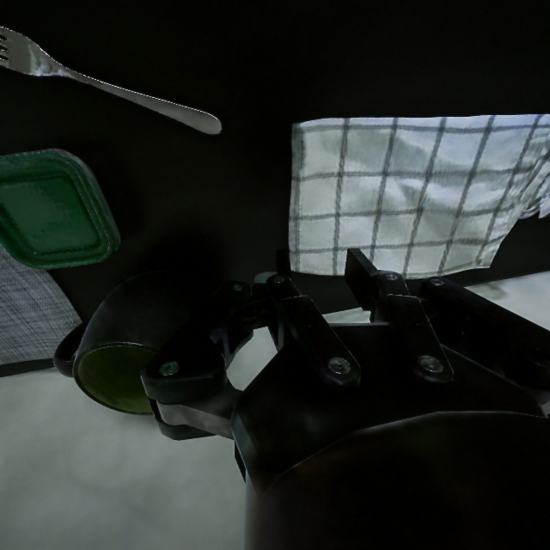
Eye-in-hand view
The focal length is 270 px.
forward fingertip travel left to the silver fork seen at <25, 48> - 8.3 centimeters
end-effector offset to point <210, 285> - 9.3 centimeters left, 7.5 centimeters down and 10.0 centimeters forward
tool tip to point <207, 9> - 17.9 centimeters
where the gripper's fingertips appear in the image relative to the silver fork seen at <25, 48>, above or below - Below
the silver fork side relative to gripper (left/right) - Left
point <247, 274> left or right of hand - Left
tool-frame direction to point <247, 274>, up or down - Down
